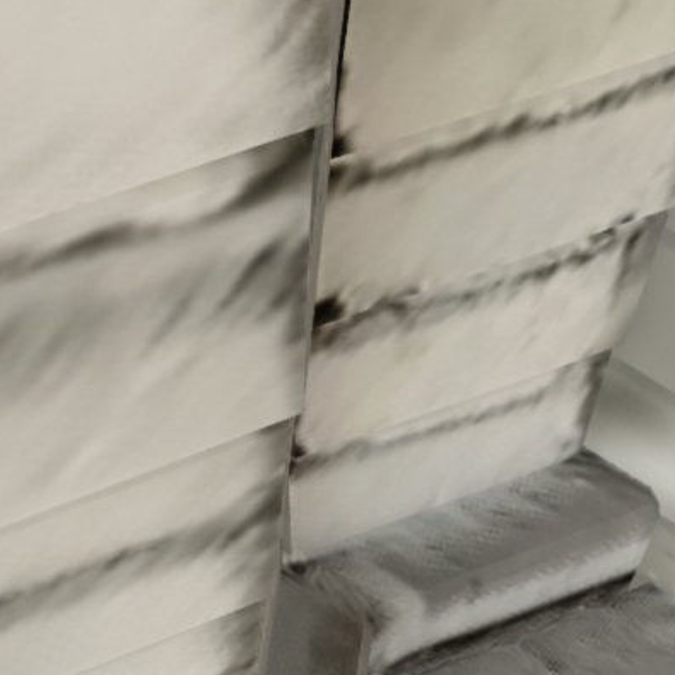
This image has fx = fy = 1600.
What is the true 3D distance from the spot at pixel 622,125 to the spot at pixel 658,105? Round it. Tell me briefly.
About 1 centimetre.
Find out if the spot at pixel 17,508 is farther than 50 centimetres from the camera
no
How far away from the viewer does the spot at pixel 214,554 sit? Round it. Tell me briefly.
Somewhere near 29 centimetres.
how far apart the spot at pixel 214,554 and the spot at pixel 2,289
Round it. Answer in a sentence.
I'd say 11 centimetres.
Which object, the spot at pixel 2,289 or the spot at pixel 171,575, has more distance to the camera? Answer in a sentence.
My answer is the spot at pixel 171,575.
